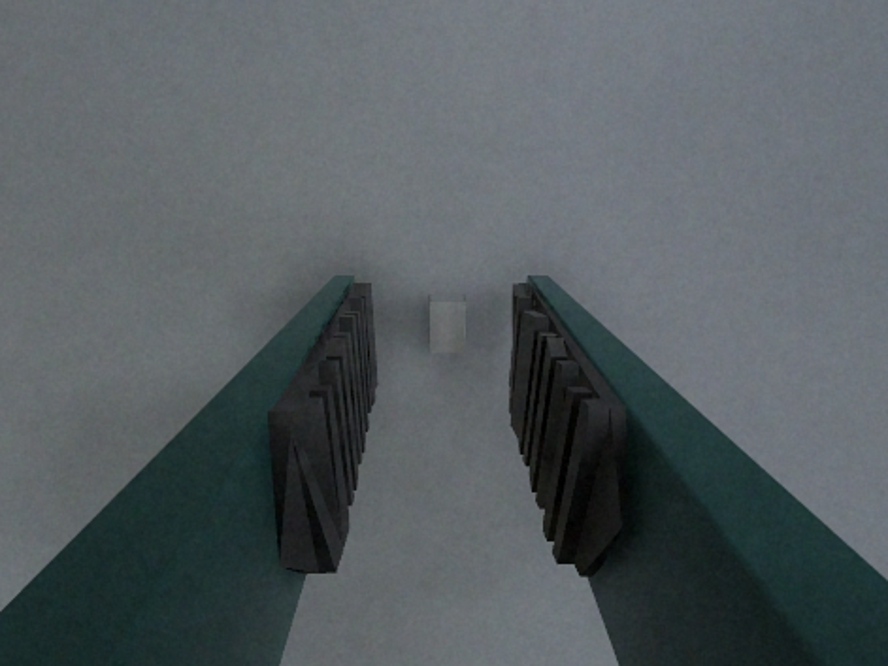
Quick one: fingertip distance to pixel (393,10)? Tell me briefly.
Around 62 millimeters, I'd say.
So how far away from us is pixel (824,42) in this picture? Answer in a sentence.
It's roughly 77 millimeters from the lens.
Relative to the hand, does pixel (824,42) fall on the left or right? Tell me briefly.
Right.
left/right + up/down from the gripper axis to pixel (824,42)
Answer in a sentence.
Move the gripper 75 millimeters right and 53 millimeters up.
